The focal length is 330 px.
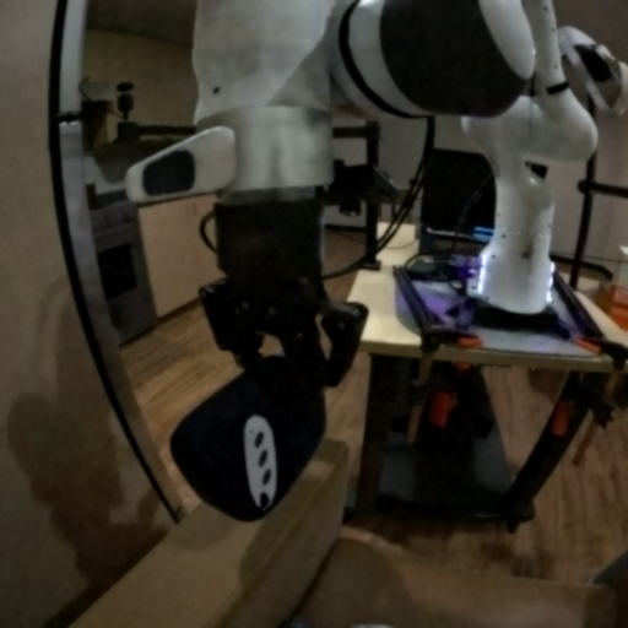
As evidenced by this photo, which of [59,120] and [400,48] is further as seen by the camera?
[59,120]

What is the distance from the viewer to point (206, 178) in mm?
160

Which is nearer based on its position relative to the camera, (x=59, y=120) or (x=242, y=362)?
(x=242, y=362)

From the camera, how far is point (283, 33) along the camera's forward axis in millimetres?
128

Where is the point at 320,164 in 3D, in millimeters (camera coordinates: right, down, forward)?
(4, -85, 174)

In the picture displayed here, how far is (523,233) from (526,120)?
194 mm

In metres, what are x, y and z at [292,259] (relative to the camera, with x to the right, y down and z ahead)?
(-0.013, -0.033, 0.192)

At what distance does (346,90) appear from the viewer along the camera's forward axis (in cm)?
17.9

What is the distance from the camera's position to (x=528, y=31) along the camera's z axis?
99mm

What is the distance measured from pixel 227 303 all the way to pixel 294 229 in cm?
11.8

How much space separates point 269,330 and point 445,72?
0.20 meters

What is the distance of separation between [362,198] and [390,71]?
109mm

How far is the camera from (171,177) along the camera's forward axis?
0.16 meters

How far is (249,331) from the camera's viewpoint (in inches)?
9.67

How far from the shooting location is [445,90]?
0.12 meters

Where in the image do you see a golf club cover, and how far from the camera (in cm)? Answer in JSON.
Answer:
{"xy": [253, 458], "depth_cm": 20.7}

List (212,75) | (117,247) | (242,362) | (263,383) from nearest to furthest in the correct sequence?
(212,75)
(263,383)
(242,362)
(117,247)

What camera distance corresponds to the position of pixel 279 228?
7.17 inches
